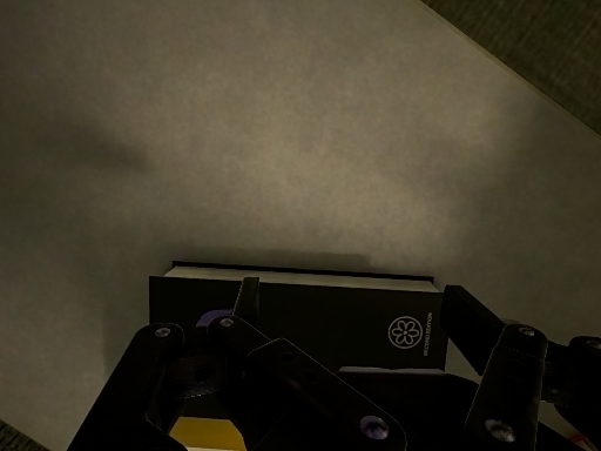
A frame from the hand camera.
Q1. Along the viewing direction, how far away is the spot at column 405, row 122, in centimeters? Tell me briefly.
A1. Depth: 29.3 centimetres.

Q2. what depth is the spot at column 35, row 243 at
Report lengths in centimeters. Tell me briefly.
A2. 31.6 centimetres from the camera.

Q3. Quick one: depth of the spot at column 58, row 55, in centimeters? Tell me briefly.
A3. The spot at column 58, row 55 sits about 29.3 centimetres away.

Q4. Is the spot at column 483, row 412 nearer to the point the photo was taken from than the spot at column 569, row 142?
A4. yes

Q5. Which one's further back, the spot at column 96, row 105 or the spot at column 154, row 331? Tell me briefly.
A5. My answer is the spot at column 96, row 105.

